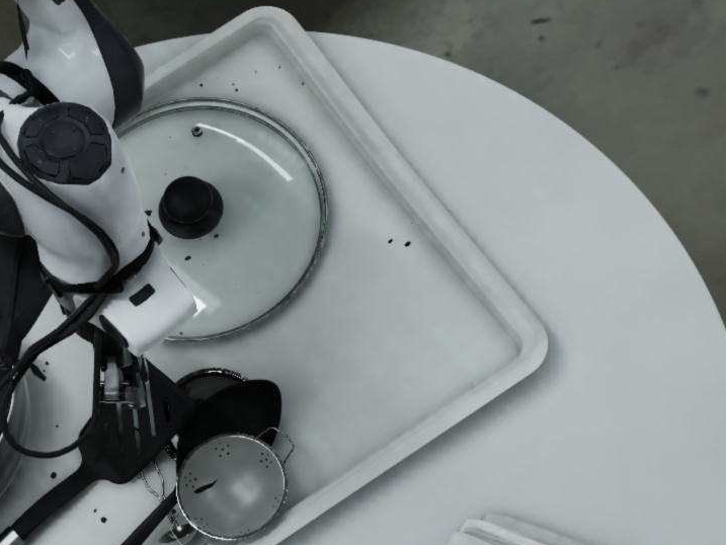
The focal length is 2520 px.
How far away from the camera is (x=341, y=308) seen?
90.15 inches

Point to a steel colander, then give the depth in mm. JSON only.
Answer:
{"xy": [240, 509], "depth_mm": 2218}

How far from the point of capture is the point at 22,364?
1.912 meters

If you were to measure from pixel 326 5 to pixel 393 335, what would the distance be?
41.18 inches

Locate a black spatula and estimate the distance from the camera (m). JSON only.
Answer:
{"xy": [97, 447], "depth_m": 2.247}

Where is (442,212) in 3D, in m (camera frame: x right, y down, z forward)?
(0.073, -0.055, 2.293)

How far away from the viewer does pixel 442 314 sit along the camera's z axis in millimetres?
2278

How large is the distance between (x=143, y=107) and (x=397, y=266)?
0.296m

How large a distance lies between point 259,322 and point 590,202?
324mm

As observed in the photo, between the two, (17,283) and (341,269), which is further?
(341,269)

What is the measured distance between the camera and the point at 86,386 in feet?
7.480

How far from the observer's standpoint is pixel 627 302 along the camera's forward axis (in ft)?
7.468

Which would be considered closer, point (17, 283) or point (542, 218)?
point (17, 283)

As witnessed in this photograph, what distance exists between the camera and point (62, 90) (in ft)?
6.303

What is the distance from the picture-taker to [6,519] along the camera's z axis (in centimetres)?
223.5

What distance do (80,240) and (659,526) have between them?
0.614 m

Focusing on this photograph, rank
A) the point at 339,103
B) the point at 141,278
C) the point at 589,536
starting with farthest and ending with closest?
the point at 339,103, the point at 589,536, the point at 141,278

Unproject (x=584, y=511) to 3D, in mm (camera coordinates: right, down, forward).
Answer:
(194, 209, 2200)

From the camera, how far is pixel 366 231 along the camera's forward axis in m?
2.318
